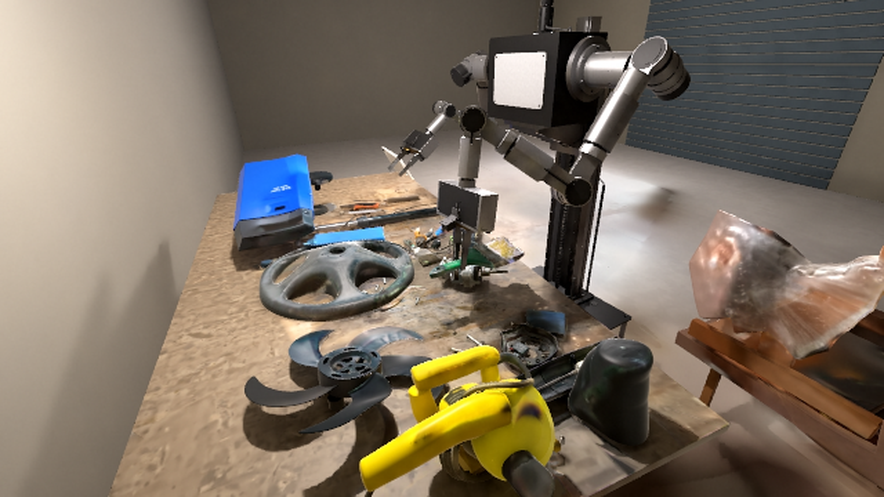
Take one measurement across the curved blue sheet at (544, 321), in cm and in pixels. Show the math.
True size ≈ 8.3 cm
Edge pixels: (526, 320), (564, 324)
Size in the image = √((564 - 526)² + (324 - 320)²) = 38 px
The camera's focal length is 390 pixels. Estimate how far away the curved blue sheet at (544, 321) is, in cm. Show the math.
Distance from the camera = focal length × true size / size in the image = 390 × 8.3 / 38 = 85.2 cm
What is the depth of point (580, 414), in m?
0.636
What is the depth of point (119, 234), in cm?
130.3
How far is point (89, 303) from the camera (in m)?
1.045
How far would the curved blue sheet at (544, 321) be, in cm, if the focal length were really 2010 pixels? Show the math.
Distance from the camera = focal length × true size / size in the image = 2010 × 8.3 / 38 = 439.0 cm
